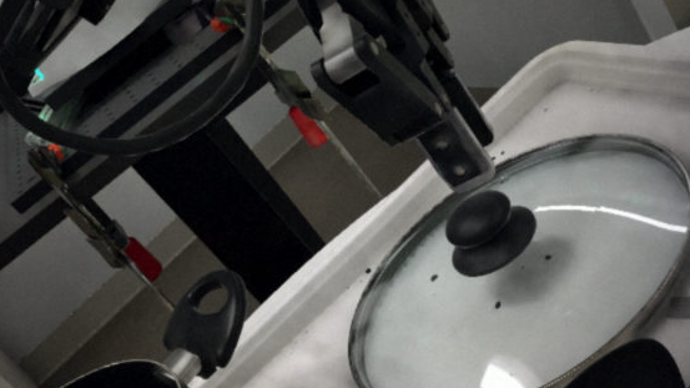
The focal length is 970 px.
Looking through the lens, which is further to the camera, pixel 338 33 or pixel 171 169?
pixel 171 169

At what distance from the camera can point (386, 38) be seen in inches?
15.04

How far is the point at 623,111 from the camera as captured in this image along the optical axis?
0.695 m

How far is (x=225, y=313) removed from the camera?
0.578m

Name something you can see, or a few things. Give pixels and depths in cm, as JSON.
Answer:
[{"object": "black pot", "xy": [216, 331], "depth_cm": 57.6}]

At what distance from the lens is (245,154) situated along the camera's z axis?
1.933 m

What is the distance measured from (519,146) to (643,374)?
0.324 metres

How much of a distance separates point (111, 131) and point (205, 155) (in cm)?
9.9

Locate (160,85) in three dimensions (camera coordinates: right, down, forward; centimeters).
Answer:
(-16.5, -9.7, 87.1)

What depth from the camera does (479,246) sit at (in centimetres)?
59.0

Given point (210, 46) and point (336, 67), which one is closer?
point (336, 67)

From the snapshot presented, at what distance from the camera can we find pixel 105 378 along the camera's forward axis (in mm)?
633

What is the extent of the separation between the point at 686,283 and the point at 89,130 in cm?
57.7

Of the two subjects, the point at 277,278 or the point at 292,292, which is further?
the point at 277,278

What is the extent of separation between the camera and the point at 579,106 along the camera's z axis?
0.738 m

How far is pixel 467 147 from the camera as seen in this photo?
16.25 inches

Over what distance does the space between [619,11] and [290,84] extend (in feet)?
4.424

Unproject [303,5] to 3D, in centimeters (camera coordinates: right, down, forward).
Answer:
(-1.5, -7.1, 36.4)
